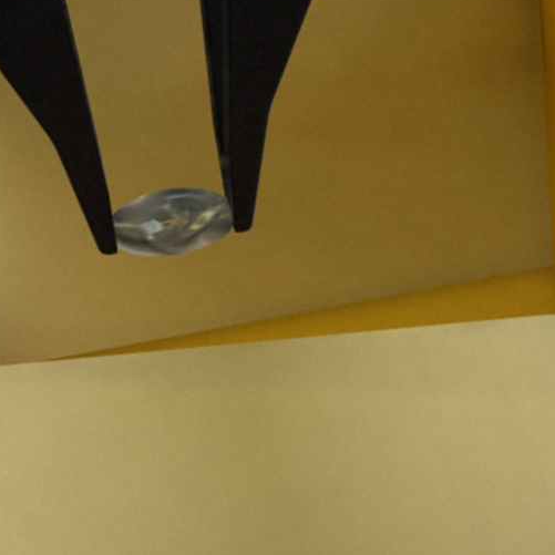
How far do you reckon the shiny metal washer at pixel (x=205, y=215) is from the surface at (x=463, y=274), in centimeters? -> 21.1
Which of the surface at (x=551, y=195) or the shiny metal washer at pixel (x=205, y=215) is the shorter distance from the camera? -> shiny metal washer at pixel (x=205, y=215)
How much distance separates the camera from the surface at (x=1, y=452), in centimeters? -> 34.6
How far is the surface at (x=551, y=195) from the surface at (x=1, y=452), in centimeters? -> 30.1
Is the surface at (x=463, y=274) nearer the camera than the surface at (x=213, y=73) is? -> No
So how far away from us is the surface at (x=311, y=222) in this picture, in centimeters? -> 60.7
does the surface at (x=288, y=95) exceed 30 cm in distance from the camera -> Yes
